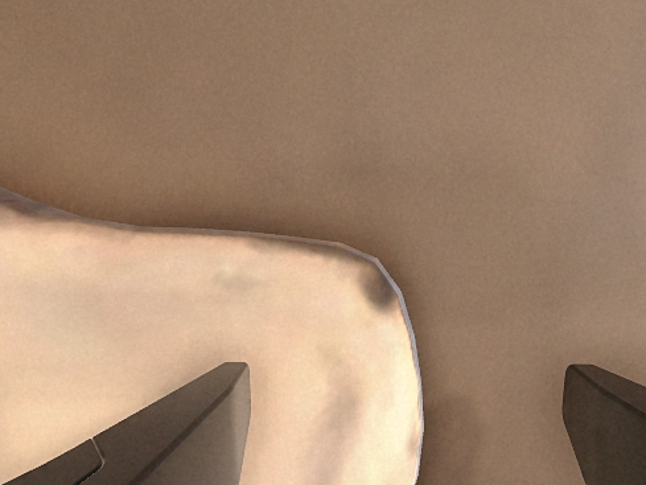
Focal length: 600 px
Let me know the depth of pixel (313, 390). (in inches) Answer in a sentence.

Pixel (313, 390) appears at a camera distance of 4.4in.

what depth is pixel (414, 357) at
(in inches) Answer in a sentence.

From the lens, pixel (414, 357) is about 4.7in away.

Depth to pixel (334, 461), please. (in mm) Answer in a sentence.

Pixel (334, 461) sits 110mm from the camera.

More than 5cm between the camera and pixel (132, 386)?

Yep.

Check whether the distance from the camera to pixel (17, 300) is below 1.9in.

Nope.

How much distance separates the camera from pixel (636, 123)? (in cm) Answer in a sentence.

Along the camera's viewing axis, pixel (636, 123) is 12.8cm out.

